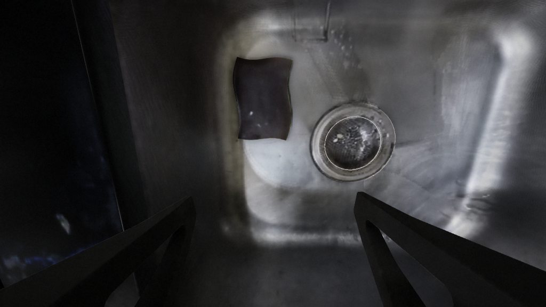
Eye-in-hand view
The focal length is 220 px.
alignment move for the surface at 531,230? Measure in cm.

right by 30.3, down by 12.1

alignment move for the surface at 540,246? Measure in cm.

right by 30.2, down by 13.0

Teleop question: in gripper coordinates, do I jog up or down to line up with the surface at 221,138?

down

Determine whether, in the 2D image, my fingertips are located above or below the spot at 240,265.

above

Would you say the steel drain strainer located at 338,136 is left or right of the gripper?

right

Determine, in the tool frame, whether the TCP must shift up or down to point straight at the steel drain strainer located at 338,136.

down

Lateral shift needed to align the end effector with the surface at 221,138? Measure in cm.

left by 6.9

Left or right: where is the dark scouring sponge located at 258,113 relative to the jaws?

left

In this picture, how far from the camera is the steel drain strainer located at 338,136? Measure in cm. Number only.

32.7

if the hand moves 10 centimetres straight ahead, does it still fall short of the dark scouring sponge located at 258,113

yes

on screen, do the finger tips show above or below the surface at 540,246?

above

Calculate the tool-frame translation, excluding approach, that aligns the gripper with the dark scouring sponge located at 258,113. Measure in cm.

left by 1.7, down by 1.1

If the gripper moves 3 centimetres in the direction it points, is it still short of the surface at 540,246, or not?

yes

